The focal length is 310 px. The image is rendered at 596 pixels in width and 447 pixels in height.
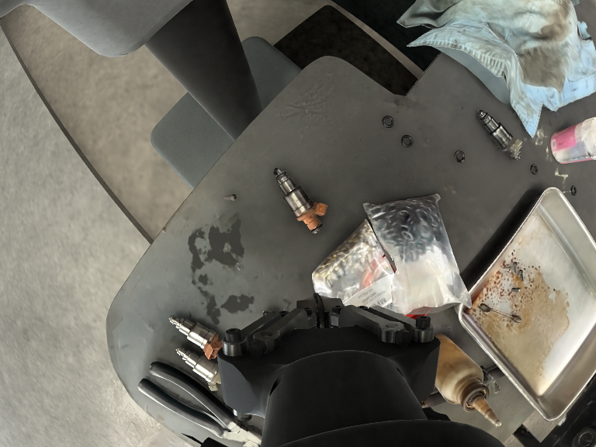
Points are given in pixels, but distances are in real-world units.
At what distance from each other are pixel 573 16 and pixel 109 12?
0.560 m

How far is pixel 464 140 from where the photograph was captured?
320 mm

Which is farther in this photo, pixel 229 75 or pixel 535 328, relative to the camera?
pixel 229 75

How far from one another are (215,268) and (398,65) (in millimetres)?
1307

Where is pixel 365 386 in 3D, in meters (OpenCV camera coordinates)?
(0.016, 0.040, 0.067)

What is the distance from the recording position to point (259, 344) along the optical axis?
0.111m

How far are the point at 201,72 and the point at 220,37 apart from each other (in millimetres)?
68

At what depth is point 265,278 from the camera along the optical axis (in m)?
0.327

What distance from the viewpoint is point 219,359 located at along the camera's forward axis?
111 millimetres

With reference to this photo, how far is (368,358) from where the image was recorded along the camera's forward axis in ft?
0.276

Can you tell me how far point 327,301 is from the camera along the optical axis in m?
0.188

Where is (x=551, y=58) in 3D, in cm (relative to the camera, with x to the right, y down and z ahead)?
(34.7, -22.6, 27.7)

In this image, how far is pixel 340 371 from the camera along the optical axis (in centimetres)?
7.6

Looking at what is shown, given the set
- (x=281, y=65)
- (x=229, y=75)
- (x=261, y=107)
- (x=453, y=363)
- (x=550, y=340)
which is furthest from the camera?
(x=281, y=65)

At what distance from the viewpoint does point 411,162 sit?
322 mm

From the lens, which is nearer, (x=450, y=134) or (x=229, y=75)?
(x=450, y=134)

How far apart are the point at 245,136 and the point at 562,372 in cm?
54.5

